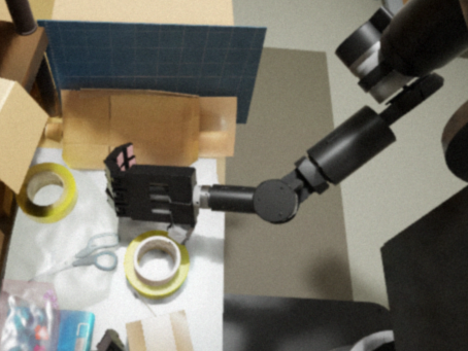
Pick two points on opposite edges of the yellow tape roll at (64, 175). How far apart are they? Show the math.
True span ~ 12.8 cm
Edge pixels: (34, 221), (62, 165)
Span in the image = sqrt((62 - 34)**2 + (221 - 165)**2) = 63 px
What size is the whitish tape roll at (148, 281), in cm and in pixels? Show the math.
True span ~ 9.8 cm
Edge pixels: (156, 235), (156, 286)
Span in the image = 286 - 235 = 51 px
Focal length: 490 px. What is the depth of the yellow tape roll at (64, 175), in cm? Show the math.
Depth = focal length * true span / span in the image = 490 * 12.8 / 63 = 99.6 cm
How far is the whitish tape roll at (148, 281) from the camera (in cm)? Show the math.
Depth = focal length * true span / span in the image = 490 * 9.8 / 51 = 94.2 cm
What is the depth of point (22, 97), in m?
0.769
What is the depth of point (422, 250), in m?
0.442
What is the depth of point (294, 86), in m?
2.220
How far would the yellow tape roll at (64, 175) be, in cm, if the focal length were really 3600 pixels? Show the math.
Depth = focal length * true span / span in the image = 3600 * 12.8 / 63 = 731.4 cm
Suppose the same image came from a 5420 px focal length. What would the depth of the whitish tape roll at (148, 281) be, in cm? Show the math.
Depth = focal length * true span / span in the image = 5420 * 9.8 / 51 = 1041.5 cm
